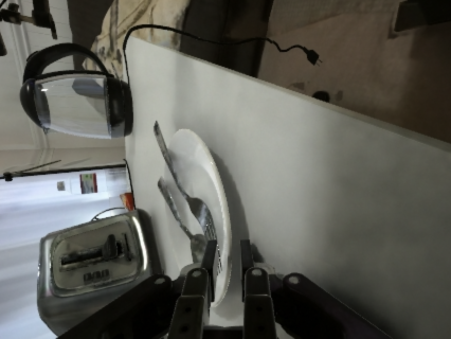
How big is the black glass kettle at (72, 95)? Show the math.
Physical size: about 21.4 cm
Edges: (70, 134), (75, 43)
Size in pixels = sqrt((75 - 70)^2 + (134 - 43)^2) = 91 px
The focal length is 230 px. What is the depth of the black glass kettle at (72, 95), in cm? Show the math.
Depth = focal length * physical size / size in pixels = 230 * 21.4 / 91 = 54.1 cm
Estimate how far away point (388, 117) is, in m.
0.762
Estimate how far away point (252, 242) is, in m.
0.167
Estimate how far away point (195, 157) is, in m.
0.227
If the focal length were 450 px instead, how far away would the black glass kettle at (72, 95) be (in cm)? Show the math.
Depth = focal length * physical size / size in pixels = 450 * 21.4 / 91 = 105.8 cm
